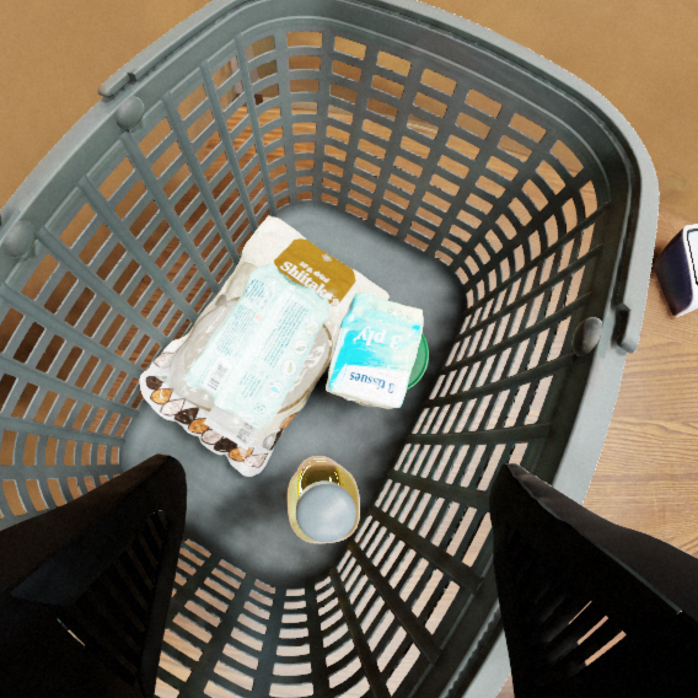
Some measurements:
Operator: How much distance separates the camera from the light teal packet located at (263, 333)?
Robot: about 13.3 inches
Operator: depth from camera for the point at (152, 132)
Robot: about 13.5 inches
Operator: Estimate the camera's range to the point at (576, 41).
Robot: about 12.6 inches
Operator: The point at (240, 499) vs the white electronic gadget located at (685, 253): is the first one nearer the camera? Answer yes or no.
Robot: yes
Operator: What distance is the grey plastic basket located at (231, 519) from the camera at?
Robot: about 13.6 inches
